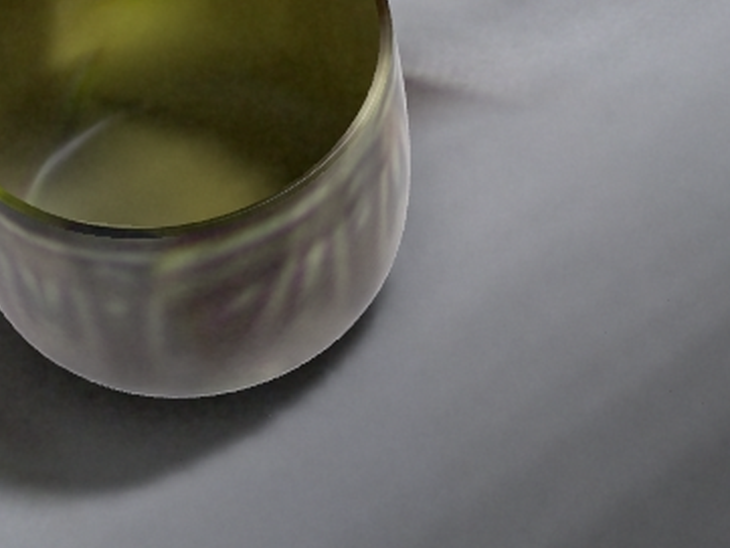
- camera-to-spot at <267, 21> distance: 0.567 m
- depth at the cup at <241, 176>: 0.567 m
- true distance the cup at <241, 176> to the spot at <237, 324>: 0.037 m
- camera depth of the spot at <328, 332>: 0.546 m
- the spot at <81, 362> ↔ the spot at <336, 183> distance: 0.040 m
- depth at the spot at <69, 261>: 0.527 m
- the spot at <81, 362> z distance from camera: 0.545 m
